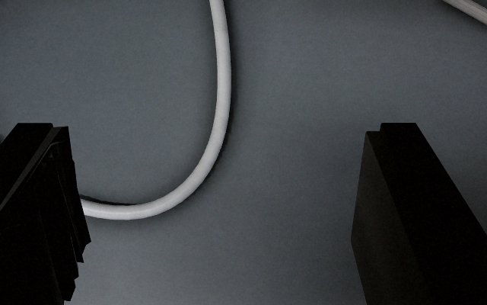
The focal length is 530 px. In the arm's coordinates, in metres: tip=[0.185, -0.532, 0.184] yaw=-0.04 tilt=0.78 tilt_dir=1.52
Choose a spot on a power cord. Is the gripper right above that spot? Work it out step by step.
Power cord: pixel (178, 197)
Spot straight below the gripper: (228, 241)
Offset right in the picture ≈ -0.025 m
Offset up in the picture ≈ 0.021 m
Picture right, in the arm's axes = (cos(yaw), sin(yaw)) = (cos(-0.04), sin(-0.04)) = (0.999, -0.040)
Picture up, in the arm's axes = (-sin(yaw), cos(yaw)) = (0.040, 0.999)
Move = offset right × picture right + offset up × picture up = -0.025 × (0.999, -0.040) + 0.021 × (0.040, 0.999) = (-0.024, 0.022) m
New position = tip + move = (0.185, -0.532) + (-0.024, 0.022) = (0.161, -0.510) m
Distance to move = √((-0.024)² + 0.022²) = 0.033 m
Lined up (within 0.02 m)? 0.033 ≥ 0.02, so no
